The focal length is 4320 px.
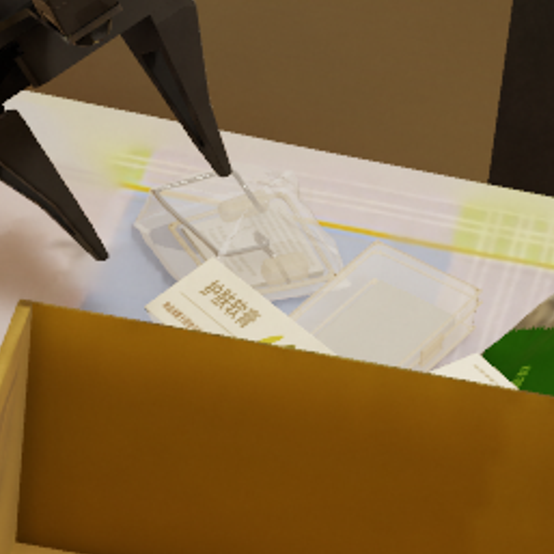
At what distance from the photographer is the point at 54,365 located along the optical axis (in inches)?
65.90

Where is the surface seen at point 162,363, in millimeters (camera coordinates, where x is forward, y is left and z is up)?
(1664, 44, -33)

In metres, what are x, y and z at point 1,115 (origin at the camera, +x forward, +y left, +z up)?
(1.726, 0.110, 0.064)

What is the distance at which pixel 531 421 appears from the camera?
5.406 ft

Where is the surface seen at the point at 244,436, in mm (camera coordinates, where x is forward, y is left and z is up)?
(1679, 13, -62)

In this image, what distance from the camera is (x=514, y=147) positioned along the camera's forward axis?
218.2 centimetres

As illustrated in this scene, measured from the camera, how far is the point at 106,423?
168.7 centimetres

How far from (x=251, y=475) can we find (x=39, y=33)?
19.4cm

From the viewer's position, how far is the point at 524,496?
1671 mm

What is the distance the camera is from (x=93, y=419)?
5.535 feet

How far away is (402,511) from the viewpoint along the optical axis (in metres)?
1.688

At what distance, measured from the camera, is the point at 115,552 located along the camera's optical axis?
1.728 m

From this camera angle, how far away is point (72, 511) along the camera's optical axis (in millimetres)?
1719
